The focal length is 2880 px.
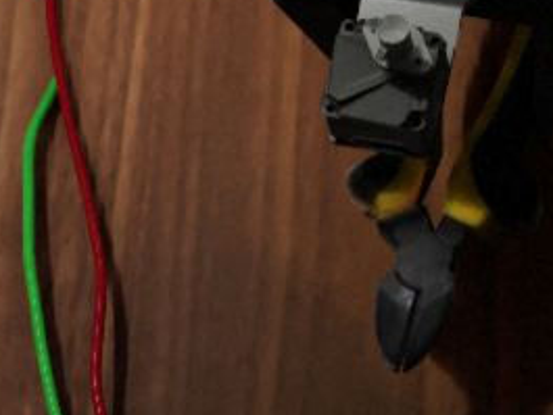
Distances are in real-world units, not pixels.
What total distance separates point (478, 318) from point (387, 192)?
0.225 ft

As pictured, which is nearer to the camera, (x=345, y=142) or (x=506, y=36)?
(x=345, y=142)

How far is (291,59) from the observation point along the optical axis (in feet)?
2.927

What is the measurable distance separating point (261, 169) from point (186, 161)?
0.024m

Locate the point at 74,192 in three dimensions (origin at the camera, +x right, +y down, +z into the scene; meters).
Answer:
(-0.062, -0.004, 0.882)

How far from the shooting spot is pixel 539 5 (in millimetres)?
738

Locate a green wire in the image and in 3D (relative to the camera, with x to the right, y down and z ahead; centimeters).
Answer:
(40,345), at (-6.9, 4.0, 84.2)

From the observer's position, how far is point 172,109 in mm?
890

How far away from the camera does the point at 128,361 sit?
0.856 meters

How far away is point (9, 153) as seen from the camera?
89.0 centimetres

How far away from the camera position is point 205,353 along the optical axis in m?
0.854

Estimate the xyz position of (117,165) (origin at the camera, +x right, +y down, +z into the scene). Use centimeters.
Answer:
(-4.9, -1.3, 88.4)

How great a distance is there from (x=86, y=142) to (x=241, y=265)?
0.065 metres

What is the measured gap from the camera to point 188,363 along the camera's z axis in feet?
2.799

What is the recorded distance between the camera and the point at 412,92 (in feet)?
2.220

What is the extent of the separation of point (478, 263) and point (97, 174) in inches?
4.79
